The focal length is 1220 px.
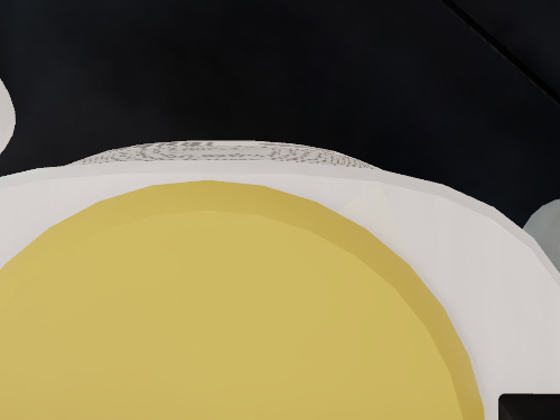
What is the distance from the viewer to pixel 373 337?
8.9 centimetres

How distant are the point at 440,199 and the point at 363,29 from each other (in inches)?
11.02

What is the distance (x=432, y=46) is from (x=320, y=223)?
11.30 inches

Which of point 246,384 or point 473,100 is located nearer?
point 246,384

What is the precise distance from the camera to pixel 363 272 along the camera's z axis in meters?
0.089

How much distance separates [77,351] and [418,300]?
0.025 meters

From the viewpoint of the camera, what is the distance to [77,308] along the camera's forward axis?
0.289 ft

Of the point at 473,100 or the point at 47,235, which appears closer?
the point at 47,235

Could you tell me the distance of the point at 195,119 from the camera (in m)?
0.362

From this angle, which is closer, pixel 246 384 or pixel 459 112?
pixel 246 384

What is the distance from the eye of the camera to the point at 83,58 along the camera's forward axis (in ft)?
1.176

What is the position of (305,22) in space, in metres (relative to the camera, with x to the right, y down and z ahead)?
(0.007, -0.056, 0.365)

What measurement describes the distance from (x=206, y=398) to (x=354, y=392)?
11 millimetres

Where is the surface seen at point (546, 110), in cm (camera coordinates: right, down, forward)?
(8.0, -3.0, 37.3)

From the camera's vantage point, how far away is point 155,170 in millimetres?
91

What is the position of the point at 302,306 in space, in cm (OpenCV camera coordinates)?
(0.2, 0.7, 8.9)

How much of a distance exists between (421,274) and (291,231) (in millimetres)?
11

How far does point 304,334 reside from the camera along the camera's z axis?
89mm

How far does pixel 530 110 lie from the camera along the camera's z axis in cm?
37.2

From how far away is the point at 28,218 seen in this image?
9.1 cm
